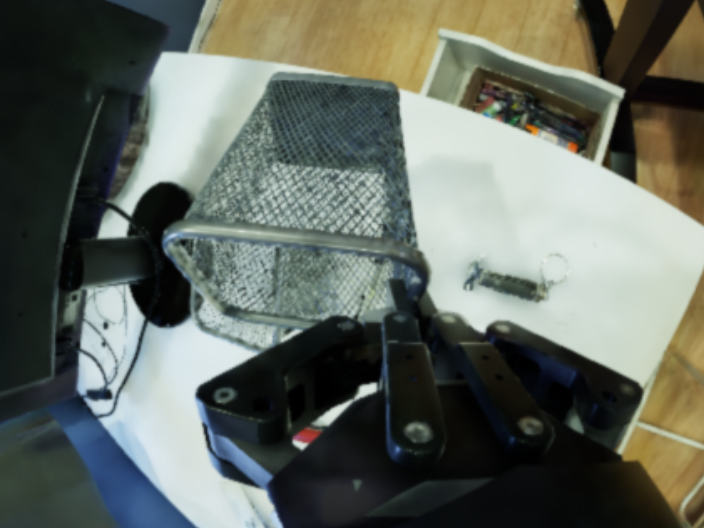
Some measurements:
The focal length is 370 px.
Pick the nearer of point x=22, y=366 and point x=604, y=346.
point x=604, y=346
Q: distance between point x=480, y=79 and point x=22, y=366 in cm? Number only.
83.9
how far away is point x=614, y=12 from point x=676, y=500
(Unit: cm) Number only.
154.5
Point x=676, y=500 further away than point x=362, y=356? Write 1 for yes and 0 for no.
1
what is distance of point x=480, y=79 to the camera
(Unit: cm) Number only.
60.0
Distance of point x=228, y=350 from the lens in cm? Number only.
43.5
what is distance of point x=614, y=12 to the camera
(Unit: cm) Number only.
74.6
